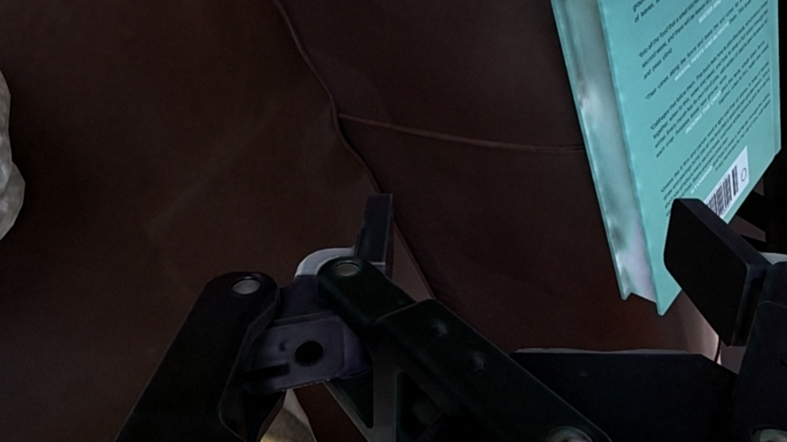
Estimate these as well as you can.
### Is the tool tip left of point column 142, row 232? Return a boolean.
False

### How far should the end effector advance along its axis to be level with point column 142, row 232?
About 127 millimetres.

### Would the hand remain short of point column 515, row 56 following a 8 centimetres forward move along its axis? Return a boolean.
True

